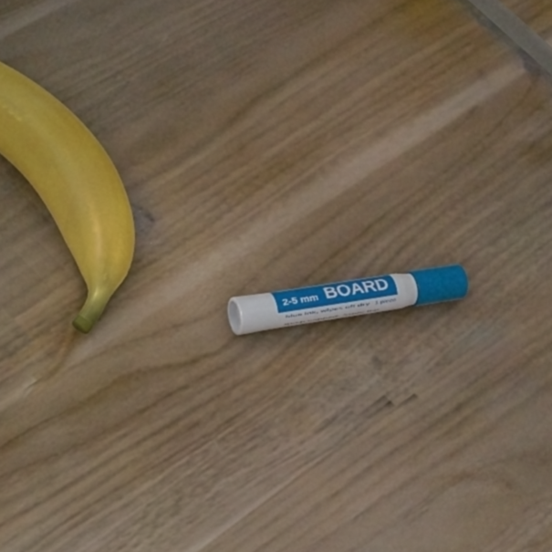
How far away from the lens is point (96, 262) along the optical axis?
0.84 metres

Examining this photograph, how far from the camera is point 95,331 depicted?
0.85 metres

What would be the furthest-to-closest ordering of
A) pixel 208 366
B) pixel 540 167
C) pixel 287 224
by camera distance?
pixel 540 167 > pixel 287 224 > pixel 208 366

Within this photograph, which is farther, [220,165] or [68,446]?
[220,165]

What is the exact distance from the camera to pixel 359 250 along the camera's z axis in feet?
2.99

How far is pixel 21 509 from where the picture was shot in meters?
0.78

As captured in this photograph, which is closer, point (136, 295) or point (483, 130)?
point (136, 295)

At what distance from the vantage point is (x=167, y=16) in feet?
3.19

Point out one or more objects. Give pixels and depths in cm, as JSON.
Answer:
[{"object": "banana", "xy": [77, 195], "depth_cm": 84.7}, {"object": "marker", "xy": [287, 306], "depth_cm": 85.9}]

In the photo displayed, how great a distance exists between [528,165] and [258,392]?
22.1 centimetres

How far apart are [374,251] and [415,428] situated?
10.3 centimetres

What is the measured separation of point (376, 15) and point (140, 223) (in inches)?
8.25

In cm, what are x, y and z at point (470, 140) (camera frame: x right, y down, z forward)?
(10.4, -7.3, 97.2)

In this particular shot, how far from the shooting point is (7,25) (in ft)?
3.10

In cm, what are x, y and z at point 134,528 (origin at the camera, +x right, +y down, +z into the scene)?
(-6.2, 11.0, 79.1)

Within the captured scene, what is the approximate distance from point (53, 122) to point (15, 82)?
0.03 meters

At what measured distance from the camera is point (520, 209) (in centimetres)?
95.1

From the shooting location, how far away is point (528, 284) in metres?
0.92
